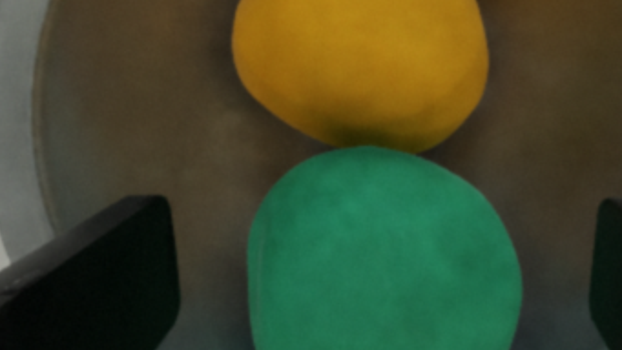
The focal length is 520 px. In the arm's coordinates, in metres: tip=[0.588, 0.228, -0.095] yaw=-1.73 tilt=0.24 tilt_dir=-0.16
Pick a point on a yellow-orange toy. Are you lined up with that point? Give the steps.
Yellow-orange toy: pixel (380, 24)
Spot straight below the gripper: (382, 238)
Gap right in the image ≈ -0.001 m
Gap up in the image ≈ 0.042 m
Image right, in the arm's axes = (cos(yaw), sin(yaw)) = (cos(-1.73), sin(-1.73)) = (-0.159, -0.987)
Image up, in the arm's axes = (-sin(yaw), cos(yaw)) = (0.987, -0.159)
Move = gap right × image right + gap up × image up = -0.001 × (-0.159, -0.987) + 0.042 × (0.987, -0.159) = (0.042, -0.006) m
New position = tip + move = (0.588, 0.228) + (0.042, -0.006) = (0.630, 0.222) m
Length of the move = √(0.042² + (-0.006)²) = 0.042 m
Lined up (within 0.02 m)? 0.042 ≥ 0.02, so no
